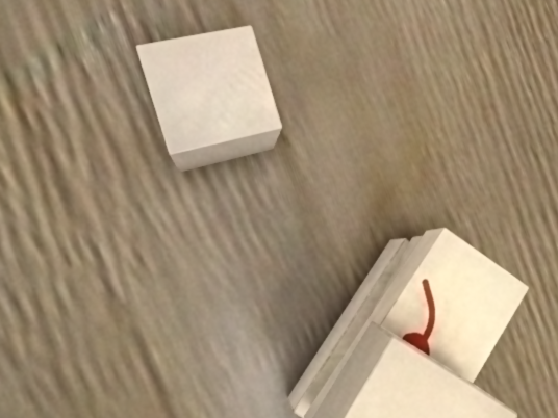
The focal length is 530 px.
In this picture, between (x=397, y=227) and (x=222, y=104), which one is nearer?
(x=222, y=104)

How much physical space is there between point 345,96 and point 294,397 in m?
0.10

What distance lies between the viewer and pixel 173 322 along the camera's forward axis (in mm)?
168

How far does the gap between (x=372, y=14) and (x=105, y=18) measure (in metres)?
0.08

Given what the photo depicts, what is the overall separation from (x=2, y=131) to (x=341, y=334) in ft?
0.37

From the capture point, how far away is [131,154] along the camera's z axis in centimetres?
17.1

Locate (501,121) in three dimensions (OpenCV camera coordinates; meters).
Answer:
(0.081, -0.032, 0.184)

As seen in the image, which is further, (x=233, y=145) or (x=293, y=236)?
(x=293, y=236)

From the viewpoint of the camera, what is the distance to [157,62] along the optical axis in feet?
0.47

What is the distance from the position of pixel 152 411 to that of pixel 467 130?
13.7 cm

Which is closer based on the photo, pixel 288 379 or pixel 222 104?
pixel 222 104

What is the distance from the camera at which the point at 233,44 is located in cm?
14.6

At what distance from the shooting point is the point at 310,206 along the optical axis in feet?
0.57

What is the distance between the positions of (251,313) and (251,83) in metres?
0.07

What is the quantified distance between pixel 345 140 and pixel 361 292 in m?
0.05

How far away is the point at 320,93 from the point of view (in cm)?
17.8

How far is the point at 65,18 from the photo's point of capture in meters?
0.17

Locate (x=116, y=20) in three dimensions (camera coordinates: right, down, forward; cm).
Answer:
(-4.8, -5.7, 17.4)

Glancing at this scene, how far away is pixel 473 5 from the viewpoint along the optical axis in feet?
0.61

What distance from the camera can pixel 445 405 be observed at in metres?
0.10

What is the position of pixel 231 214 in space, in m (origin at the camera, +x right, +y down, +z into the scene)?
(-0.014, 0.002, 0.172)
